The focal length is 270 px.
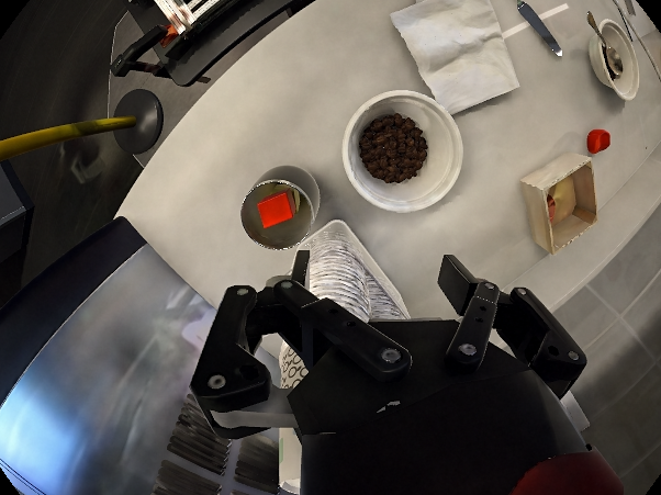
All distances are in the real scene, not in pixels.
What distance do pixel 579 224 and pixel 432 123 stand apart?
0.355m

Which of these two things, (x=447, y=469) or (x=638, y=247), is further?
(x=638, y=247)

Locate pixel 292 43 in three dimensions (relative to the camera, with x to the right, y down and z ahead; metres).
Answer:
(-0.051, -0.274, 0.292)

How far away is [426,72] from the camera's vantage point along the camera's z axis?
28.0 centimetres

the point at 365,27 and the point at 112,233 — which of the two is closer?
the point at 365,27

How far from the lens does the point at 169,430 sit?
261 mm

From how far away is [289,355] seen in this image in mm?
204

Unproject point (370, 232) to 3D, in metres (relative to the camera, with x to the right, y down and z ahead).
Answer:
(0.062, -0.024, 0.415)

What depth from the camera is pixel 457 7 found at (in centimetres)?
23.6

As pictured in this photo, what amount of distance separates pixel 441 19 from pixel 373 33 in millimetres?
96

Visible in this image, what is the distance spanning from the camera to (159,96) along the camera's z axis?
1017 millimetres

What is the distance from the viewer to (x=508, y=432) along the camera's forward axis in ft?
0.098

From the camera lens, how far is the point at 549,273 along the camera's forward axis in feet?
1.321

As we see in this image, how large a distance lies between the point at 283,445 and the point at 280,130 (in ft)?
1.171

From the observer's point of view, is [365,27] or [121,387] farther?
[365,27]

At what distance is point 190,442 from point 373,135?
1.619ft

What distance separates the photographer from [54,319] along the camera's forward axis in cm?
20.6
